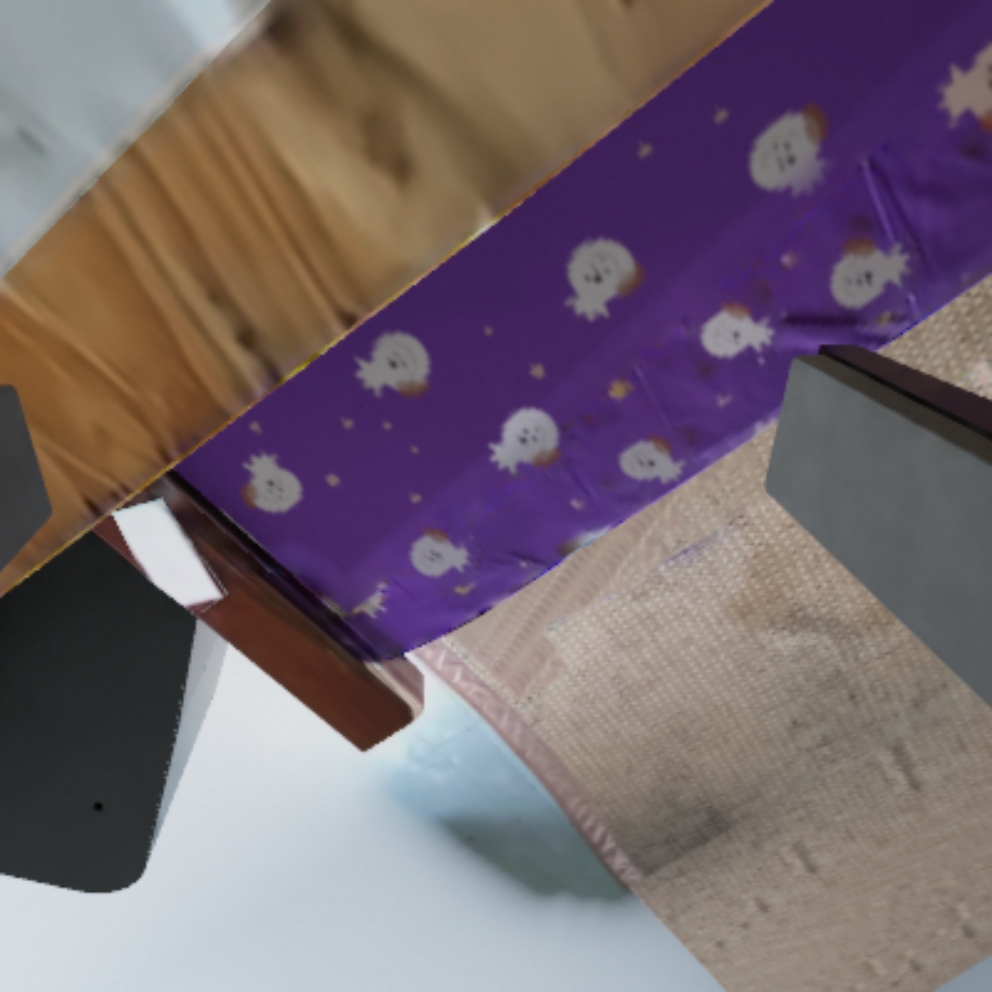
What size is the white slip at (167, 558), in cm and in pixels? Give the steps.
Actual size ≈ 9.6 cm
Edges: (132, 506), (203, 609)
Size in the image = √((203 − 132)² + (609 − 506)²) = 125 px
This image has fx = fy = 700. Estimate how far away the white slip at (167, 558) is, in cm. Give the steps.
Depth = focal length × actual size / size in the image = 700 × 9.6 / 125 = 53.8 cm
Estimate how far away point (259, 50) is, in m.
0.119
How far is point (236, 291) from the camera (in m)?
0.138
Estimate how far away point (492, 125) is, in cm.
12.2
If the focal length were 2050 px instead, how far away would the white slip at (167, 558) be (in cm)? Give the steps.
Depth = focal length × actual size / size in the image = 2050 × 9.6 / 125 = 157.4 cm
